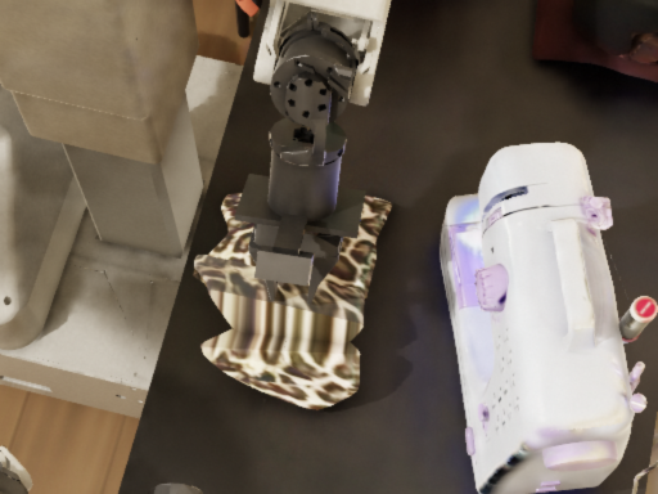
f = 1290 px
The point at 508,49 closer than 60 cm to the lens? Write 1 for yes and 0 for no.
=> 0
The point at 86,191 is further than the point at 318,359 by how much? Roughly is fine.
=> 49 cm
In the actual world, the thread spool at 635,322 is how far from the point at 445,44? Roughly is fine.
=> 48 cm
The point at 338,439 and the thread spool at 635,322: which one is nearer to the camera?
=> The thread spool at 635,322
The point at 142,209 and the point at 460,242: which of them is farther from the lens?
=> The point at 142,209
